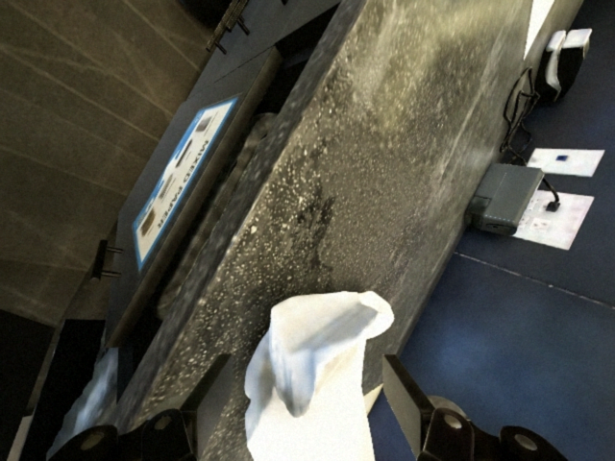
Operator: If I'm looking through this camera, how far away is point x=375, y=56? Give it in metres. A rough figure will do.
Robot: Roughly 0.15 metres.
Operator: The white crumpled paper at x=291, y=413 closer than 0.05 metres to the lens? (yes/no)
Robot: no
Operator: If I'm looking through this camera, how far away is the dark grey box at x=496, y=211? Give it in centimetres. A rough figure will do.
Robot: It's about 46 centimetres away.
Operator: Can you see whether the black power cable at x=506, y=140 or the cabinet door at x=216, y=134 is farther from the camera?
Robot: The farther one is the black power cable.
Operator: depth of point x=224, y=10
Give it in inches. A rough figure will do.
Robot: Looks like 24 inches.
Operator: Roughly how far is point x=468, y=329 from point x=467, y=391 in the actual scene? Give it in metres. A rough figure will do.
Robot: I'd say 0.13 metres.
